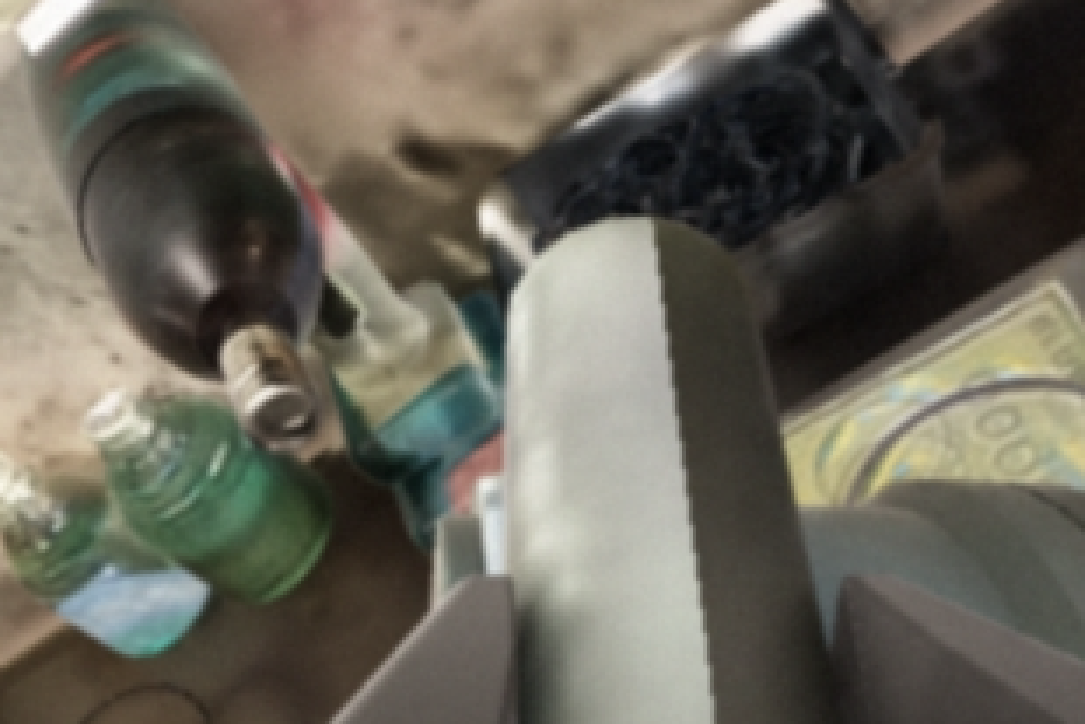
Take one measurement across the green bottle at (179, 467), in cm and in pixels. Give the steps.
Actual size ≈ 10.8 cm
Endpoints: (91, 401), (311, 568)
Size in pixels = sqrt((311 - 91)^2 + (568 - 401)^2) = 276 px
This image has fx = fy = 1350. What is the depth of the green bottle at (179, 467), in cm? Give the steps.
Distance from the camera = focal length * actual size / size in pixels = 1350 * 10.8 / 276 = 52.8 cm
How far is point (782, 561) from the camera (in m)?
0.082
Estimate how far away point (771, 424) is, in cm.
9.2
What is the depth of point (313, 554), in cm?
55.0
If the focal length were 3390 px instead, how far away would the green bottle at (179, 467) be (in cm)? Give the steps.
Distance from the camera = focal length * actual size / size in pixels = 3390 * 10.8 / 276 = 132.7 cm
